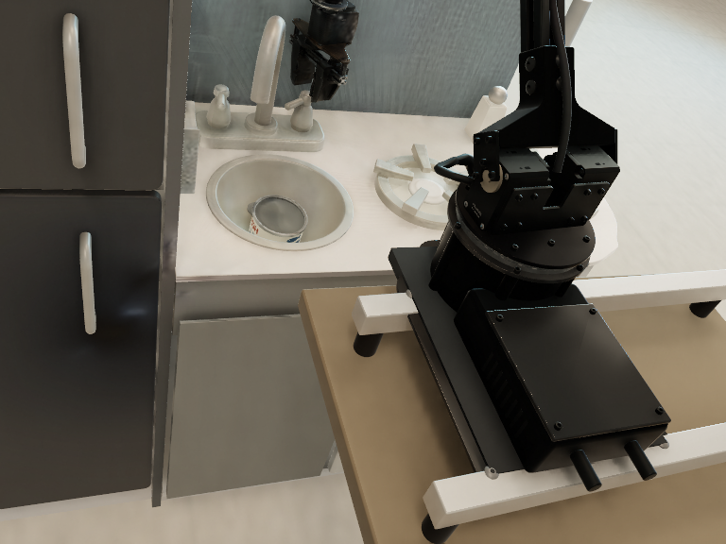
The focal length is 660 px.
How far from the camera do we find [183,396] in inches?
28.99

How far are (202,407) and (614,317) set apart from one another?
1.522 ft

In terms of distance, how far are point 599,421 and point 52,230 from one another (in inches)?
17.64

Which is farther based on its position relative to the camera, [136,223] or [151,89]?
[136,223]

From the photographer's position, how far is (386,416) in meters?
0.447

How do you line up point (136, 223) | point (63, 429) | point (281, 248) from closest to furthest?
point (136, 223)
point (281, 248)
point (63, 429)

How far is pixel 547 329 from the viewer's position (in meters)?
0.421

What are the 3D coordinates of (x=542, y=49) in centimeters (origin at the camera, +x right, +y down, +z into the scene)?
(10.9, -13.5, 39.8)

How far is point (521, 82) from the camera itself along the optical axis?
0.417 metres

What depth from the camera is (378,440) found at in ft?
1.420

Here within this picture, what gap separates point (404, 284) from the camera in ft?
1.554

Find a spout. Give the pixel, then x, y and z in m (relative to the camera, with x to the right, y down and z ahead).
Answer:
(271, 70), at (-0.090, -0.199, 0.646)

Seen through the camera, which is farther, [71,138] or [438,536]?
[71,138]

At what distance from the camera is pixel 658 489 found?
460 millimetres

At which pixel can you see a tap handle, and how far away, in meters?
(299, 121), 0.788 meters

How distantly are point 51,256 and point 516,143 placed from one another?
0.407 metres

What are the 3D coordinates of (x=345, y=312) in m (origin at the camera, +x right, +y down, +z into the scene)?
(-0.014, 0.031, 0.507)

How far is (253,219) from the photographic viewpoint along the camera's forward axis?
0.729 metres

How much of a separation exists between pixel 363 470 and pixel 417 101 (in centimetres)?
61.8
